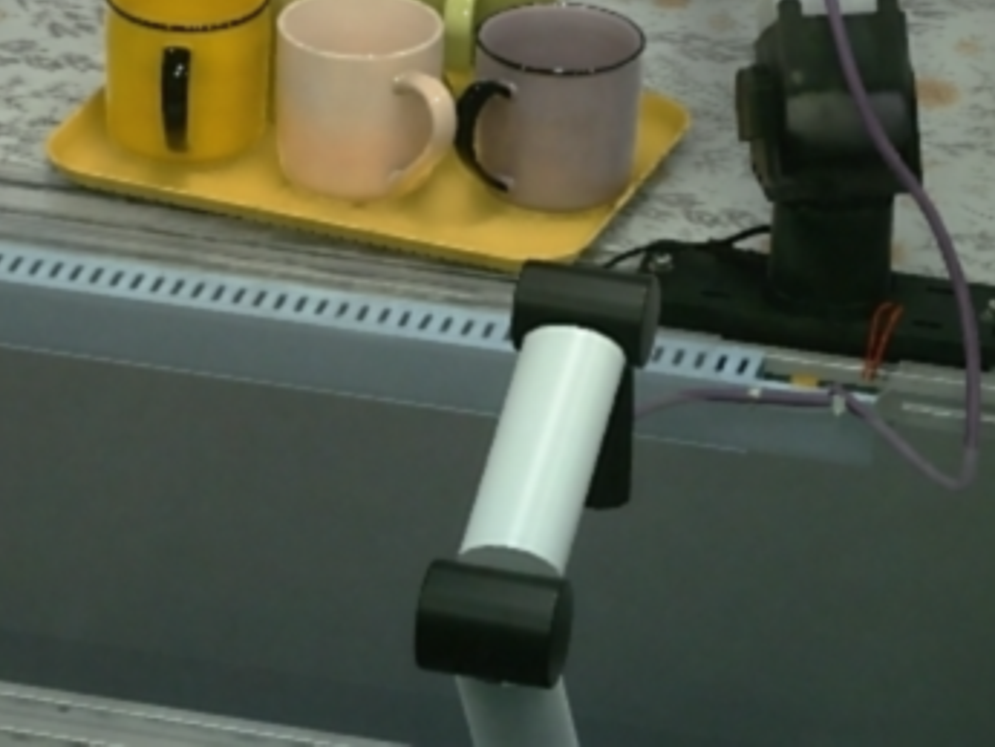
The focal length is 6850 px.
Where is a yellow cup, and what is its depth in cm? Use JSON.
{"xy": [214, 85], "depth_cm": 365.0}
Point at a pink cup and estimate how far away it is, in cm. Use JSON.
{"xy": [330, 53], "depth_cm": 359.6}
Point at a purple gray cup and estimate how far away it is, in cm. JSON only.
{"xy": [526, 131], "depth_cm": 360.4}
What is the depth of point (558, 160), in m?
3.607
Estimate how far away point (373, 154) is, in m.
3.616
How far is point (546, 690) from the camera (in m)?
2.797
